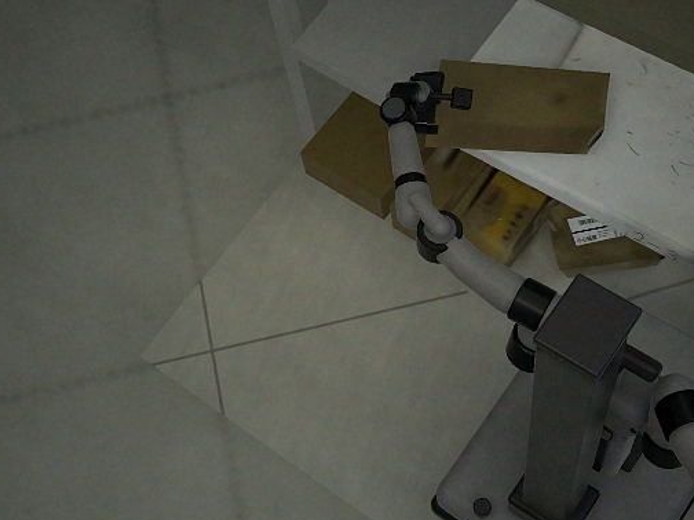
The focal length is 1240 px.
Of the spot at pixel 455,224 and the spot at pixel 602,325, which is a longer way from the camera? Return JSON. Answer: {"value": "spot at pixel 455,224"}
the spot at pixel 565,421 or the spot at pixel 552,85 nearer to camera
Return JSON. Answer: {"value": "spot at pixel 565,421"}
So how far away from us is the spot at pixel 603,105 in this picture (m)? Return JSON. Answer: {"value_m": 2.74}
Camera distance of the spot at pixel 499,132 (m)? Return JSON. Answer: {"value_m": 2.76}
The spot at pixel 558,141 is how far from the camera (m)? Return JSON. Answer: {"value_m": 2.74}
